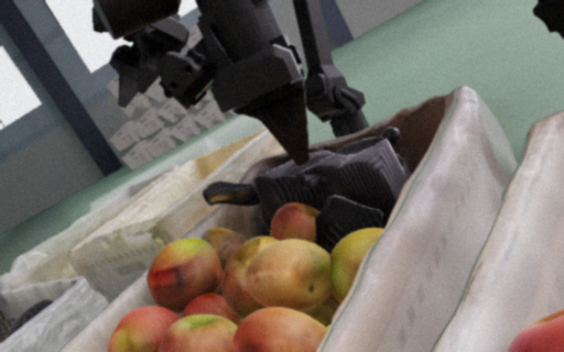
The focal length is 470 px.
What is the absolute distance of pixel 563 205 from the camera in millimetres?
301

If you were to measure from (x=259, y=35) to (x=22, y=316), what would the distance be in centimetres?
58.9

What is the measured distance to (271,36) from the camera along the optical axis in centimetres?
37.9

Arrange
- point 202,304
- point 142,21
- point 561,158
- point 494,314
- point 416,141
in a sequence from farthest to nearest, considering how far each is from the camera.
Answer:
point 416,141 > point 202,304 > point 142,21 > point 561,158 > point 494,314

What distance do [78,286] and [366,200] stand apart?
0.475 m

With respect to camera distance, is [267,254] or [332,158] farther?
[332,158]

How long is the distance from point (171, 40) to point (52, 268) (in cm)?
77.9

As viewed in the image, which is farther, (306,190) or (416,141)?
(416,141)

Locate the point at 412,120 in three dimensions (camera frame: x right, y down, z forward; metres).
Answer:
(0.157, -0.067, 0.561)

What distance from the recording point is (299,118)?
0.377 metres

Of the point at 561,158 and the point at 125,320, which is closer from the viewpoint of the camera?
the point at 561,158

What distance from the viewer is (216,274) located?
520mm

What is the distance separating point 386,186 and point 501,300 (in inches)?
7.93

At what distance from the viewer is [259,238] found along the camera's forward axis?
0.464 m

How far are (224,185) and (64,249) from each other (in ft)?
2.447

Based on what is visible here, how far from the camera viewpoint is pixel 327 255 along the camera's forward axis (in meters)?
0.390

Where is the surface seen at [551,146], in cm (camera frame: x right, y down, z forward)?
(18.9, -2.1, 32.7)

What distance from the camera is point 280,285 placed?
365 mm

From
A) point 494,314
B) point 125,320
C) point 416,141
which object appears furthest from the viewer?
point 416,141

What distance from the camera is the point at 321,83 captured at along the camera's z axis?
2.784 ft

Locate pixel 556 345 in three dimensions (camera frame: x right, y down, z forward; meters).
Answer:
(0.102, 0.063, 0.172)

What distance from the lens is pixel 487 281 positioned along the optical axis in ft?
0.775

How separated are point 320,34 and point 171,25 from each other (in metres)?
0.340
